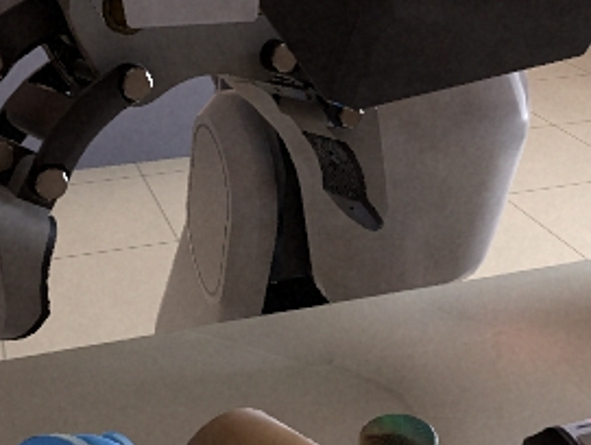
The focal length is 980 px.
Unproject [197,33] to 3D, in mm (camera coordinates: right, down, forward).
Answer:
(-26, -50, 260)

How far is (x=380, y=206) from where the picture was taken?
0.318m

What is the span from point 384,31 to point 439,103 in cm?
48.9

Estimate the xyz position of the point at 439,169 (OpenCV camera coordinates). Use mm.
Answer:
(97, -36, 669)

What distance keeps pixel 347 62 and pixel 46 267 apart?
10.4cm

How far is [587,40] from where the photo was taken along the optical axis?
0.207 m

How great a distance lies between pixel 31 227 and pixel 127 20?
58mm

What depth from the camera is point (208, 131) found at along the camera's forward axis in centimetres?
74.9

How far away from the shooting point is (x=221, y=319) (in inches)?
32.47

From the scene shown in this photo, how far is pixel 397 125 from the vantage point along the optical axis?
0.644 metres

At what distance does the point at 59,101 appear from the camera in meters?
0.249

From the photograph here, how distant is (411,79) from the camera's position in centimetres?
18.4

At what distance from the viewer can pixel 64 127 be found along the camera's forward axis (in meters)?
0.240

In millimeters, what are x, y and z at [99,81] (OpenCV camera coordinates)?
(-49, -35, 244)

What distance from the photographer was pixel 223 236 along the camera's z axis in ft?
2.481
